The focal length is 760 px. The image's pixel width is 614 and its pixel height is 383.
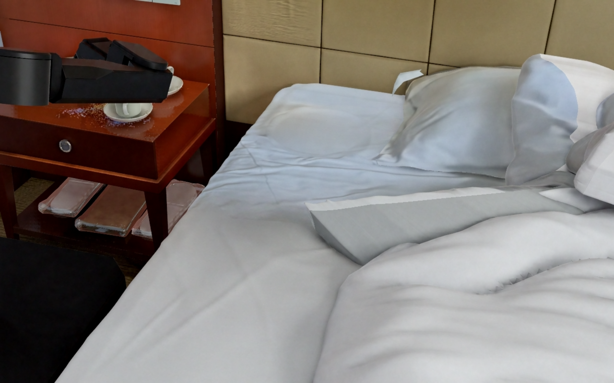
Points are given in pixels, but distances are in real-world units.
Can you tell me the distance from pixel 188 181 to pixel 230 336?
4.229ft

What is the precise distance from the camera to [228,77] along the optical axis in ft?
7.789

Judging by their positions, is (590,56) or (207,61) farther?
(207,61)

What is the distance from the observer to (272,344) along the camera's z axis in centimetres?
130.7

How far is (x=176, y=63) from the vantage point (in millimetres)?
2327

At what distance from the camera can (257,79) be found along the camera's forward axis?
2346 millimetres

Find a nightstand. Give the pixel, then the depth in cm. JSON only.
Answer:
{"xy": [47, 135], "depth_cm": 209.2}

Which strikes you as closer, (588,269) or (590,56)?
(588,269)

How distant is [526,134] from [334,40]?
73.5cm

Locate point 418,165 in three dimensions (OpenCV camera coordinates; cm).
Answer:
(27.0, -6.2, 183.1)

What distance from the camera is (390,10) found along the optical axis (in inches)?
83.15

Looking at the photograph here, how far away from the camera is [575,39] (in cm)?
200.7

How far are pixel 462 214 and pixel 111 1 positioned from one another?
4.467 ft

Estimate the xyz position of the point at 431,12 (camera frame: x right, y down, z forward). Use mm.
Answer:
(343, -496, 2083)

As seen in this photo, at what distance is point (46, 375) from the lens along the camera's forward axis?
5.267ft

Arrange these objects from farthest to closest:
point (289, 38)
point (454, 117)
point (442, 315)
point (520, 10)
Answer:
1. point (289, 38)
2. point (520, 10)
3. point (454, 117)
4. point (442, 315)

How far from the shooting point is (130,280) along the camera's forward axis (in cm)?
227.3

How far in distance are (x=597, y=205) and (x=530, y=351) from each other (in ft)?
1.712

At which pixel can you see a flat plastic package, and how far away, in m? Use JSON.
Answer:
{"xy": [77, 196], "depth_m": 2.418}
